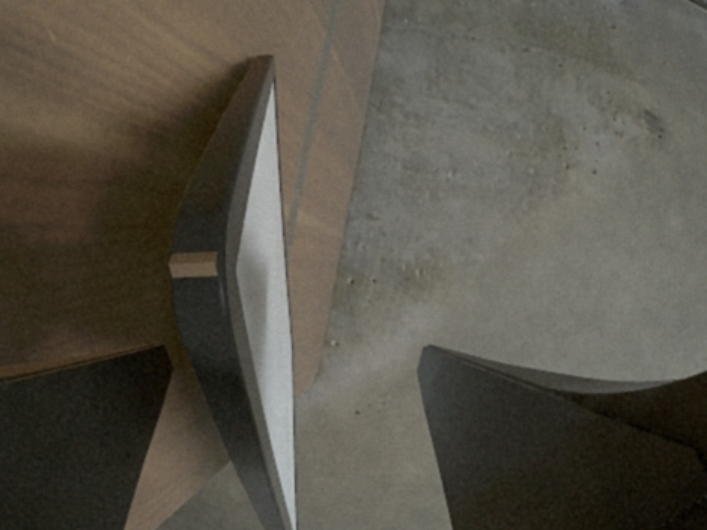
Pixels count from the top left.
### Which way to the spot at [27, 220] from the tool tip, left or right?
left

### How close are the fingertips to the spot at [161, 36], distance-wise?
about 14.4 cm

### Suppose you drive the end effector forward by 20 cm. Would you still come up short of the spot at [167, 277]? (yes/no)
no

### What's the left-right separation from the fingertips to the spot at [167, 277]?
6.9 cm to the left

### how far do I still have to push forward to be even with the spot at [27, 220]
about 2.2 cm

